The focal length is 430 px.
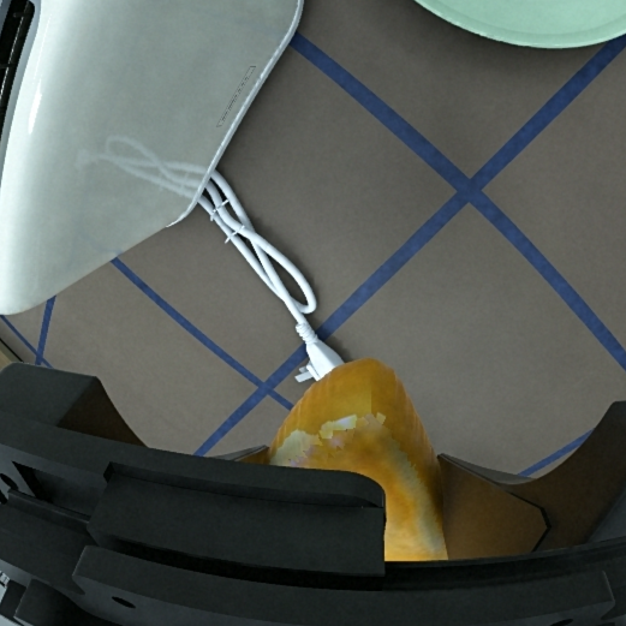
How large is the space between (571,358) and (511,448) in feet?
0.36

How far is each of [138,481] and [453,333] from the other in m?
0.29

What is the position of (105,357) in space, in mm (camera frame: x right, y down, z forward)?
(-230, 51, 437)

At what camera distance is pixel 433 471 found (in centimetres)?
13.1

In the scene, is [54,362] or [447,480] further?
[54,362]

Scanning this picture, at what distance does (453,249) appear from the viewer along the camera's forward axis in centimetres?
26.9

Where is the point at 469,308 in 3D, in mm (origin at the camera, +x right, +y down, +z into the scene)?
(109, -3, 287)

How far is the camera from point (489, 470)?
0.355 ft

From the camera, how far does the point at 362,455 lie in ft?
0.38

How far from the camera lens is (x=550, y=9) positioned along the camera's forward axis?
0.552 feet

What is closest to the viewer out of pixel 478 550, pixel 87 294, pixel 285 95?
pixel 478 550

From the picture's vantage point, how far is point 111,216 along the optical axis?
196mm

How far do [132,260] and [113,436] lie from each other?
1.070ft

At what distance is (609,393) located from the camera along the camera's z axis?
0.947ft

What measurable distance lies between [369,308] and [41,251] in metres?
0.22

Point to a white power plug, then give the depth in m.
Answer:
[317,350], 0.321 m

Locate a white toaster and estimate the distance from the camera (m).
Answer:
(130, 83), 0.135 m

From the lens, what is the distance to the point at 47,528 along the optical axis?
40 mm

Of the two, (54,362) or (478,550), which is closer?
(478,550)
